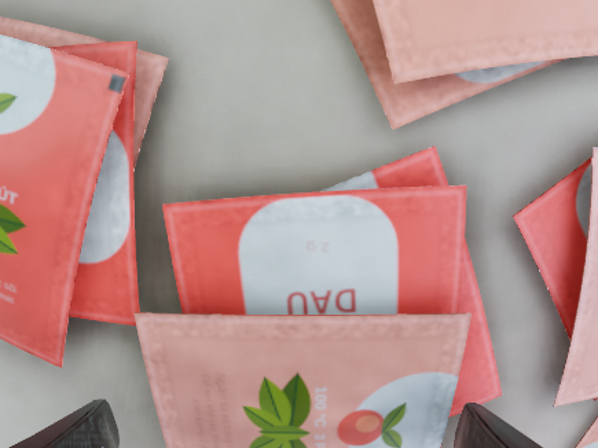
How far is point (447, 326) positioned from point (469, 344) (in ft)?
0.067

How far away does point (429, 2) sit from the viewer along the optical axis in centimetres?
7.8

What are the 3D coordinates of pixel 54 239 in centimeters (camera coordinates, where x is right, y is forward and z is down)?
(-5.4, 8.8, 0.3)

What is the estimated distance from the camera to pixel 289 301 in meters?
0.096

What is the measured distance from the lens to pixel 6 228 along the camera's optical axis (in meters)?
0.085

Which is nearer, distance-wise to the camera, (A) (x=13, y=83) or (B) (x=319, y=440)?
(A) (x=13, y=83)

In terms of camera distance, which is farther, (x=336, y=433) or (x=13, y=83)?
(x=336, y=433)

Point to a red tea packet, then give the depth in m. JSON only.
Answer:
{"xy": [17, 177], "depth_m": 0.082}

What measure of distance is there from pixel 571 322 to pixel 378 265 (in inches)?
2.43

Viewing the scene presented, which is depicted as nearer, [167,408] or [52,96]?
[52,96]

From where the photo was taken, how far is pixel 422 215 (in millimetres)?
92

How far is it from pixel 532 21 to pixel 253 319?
0.289ft

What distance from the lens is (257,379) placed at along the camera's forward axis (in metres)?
0.096

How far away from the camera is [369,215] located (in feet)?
0.300

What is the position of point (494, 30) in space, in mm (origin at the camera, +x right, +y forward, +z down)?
(40, 79, -40)

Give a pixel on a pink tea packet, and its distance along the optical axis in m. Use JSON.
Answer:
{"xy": [359, 384], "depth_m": 0.095}

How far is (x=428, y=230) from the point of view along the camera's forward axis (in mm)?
92

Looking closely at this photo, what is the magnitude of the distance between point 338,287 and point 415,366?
2.6 cm

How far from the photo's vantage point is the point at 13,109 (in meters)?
0.079
